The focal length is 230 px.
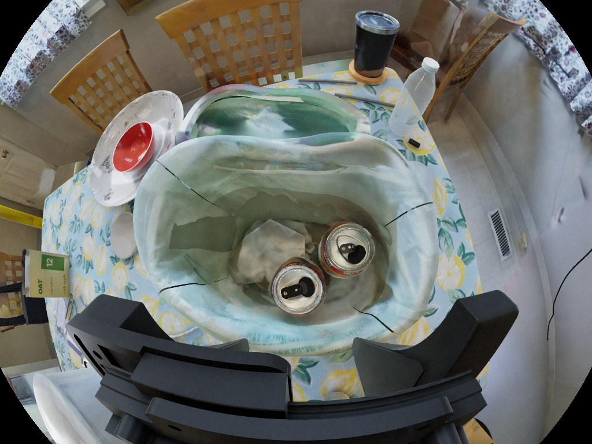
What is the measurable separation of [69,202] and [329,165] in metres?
0.856

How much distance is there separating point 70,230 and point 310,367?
79.5 cm

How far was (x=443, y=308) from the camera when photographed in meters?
0.351

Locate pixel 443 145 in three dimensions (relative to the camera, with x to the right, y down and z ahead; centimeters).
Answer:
(94.6, -48.9, 119.3)

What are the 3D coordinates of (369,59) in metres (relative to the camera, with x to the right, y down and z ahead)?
(0.162, -0.359, 0.396)

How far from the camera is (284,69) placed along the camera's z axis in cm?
65.7

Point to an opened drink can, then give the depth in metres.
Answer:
(355, 245), 0.239 metres

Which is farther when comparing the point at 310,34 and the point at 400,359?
the point at 310,34

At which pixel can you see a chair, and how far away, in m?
(108,52), 0.451 m

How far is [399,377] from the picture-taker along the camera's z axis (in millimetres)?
69

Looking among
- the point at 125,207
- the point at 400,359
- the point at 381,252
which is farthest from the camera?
the point at 125,207

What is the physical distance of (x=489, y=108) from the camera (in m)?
1.010

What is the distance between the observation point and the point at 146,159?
0.430 metres

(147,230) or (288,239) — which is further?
(288,239)

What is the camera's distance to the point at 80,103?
54.3 centimetres

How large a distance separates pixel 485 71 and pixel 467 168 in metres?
0.708

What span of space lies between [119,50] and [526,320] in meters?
2.623

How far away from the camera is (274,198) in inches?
11.82

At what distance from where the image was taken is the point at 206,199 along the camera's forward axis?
256 millimetres
